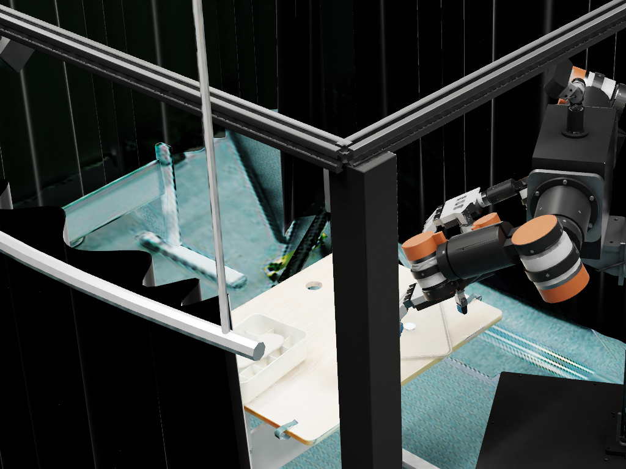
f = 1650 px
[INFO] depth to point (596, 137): 417 cm.
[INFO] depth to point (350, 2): 566 cm.
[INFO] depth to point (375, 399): 285 cm.
